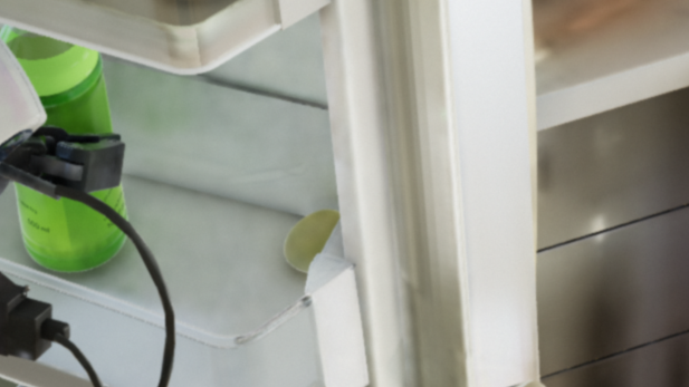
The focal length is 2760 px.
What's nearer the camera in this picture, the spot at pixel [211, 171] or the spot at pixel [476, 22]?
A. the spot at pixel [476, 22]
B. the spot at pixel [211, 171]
A
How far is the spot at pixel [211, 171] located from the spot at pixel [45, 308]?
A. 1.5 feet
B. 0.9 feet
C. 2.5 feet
B
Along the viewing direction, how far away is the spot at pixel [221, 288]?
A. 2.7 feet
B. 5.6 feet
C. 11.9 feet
B
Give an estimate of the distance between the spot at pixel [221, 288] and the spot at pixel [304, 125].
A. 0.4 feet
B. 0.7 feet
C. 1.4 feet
A
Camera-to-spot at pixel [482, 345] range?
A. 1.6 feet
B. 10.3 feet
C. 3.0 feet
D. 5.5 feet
D
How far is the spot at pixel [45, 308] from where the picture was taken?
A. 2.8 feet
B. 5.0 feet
B
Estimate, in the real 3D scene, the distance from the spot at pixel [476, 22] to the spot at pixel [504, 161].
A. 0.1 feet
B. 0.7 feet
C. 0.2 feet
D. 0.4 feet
D
